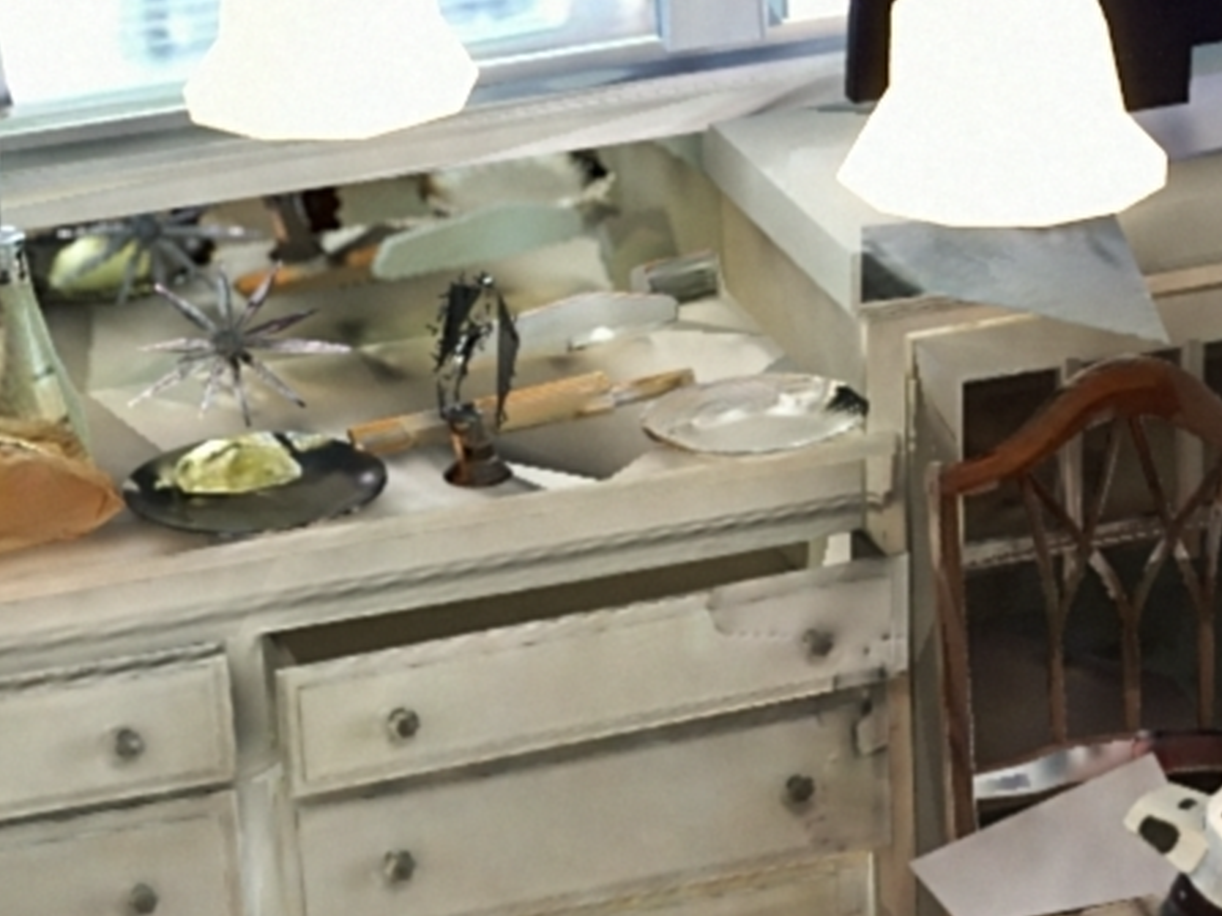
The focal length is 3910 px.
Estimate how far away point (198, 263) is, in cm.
414.7
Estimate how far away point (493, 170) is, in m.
4.204
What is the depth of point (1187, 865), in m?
2.800
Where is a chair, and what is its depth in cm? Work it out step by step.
Position in the image: (1133, 392)
Edge pixels: (1119, 355), (1145, 757)
Span in the image = √((1145 − 1119)² + (757 − 355)²) = 403 px
True span ≈ 42.4 cm
Depth = focal length × true span / span in the image = 3910 × 42.4 / 403 = 411.4 cm
